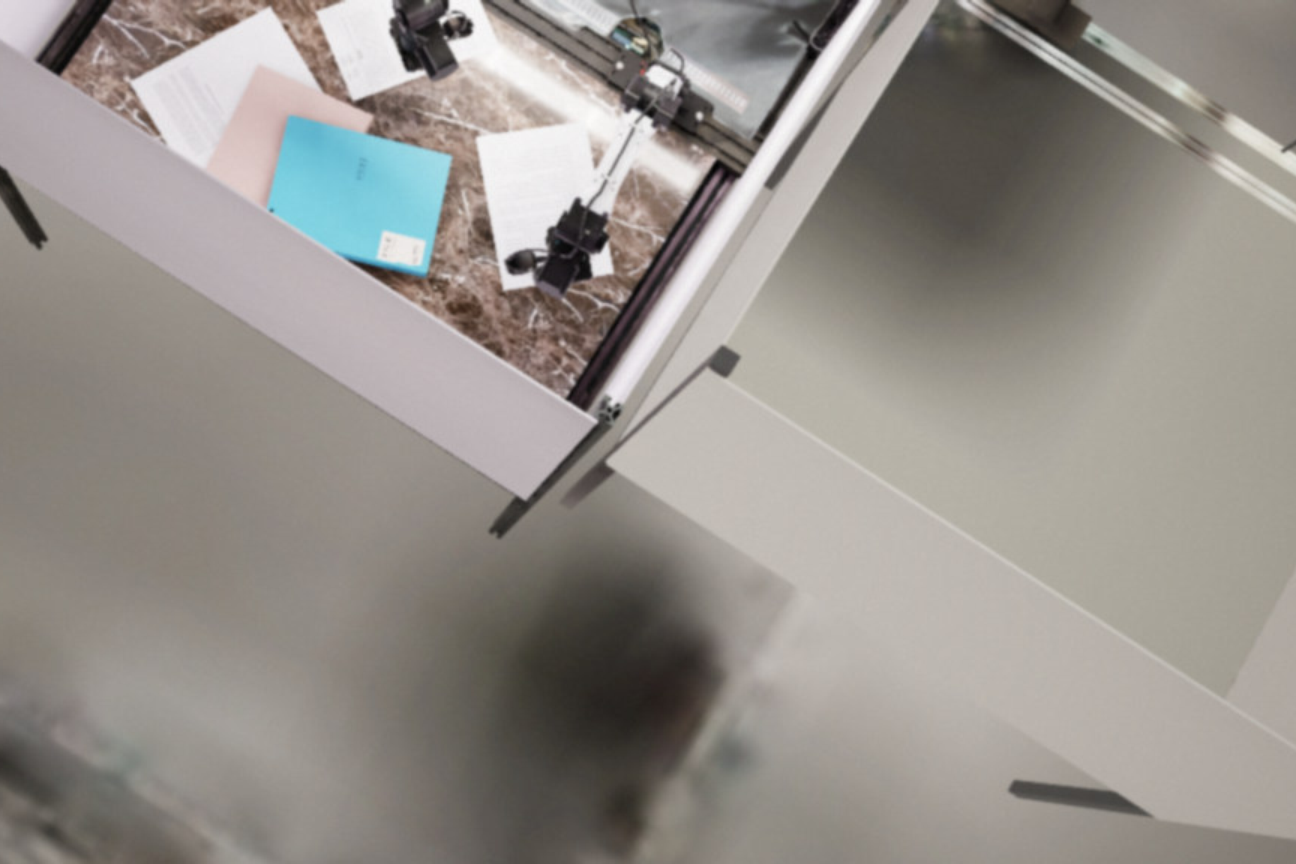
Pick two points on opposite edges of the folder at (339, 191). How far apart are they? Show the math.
Actual size: about 30.9 cm
Edges: (274, 175), (439, 217)
Size in the image = sqrt((439 - 274)^2 + (217 - 175)^2) = 170 px
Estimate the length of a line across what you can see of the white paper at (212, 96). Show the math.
Actual size: about 29.6 cm
Edges: (159, 130), (294, 46)
Size in the image = sqrt((294 - 159)^2 + (130 - 46)^2) = 159 px
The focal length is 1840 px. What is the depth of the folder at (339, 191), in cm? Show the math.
Distance from the camera = focal length * actual size / size in the image = 1840 * 30.9 / 170 = 334.4 cm
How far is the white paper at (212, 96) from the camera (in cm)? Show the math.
Distance from the camera = focal length * actual size / size in the image = 1840 * 29.6 / 159 = 342.5 cm
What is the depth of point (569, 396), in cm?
343.8
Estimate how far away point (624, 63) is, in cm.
347.1
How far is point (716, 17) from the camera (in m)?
3.519
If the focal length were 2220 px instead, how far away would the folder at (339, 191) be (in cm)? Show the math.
Distance from the camera = focal length * actual size / size in the image = 2220 * 30.9 / 170 = 403.5 cm
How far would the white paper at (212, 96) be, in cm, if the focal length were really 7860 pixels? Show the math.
Distance from the camera = focal length * actual size / size in the image = 7860 * 29.6 / 159 = 1463.2 cm
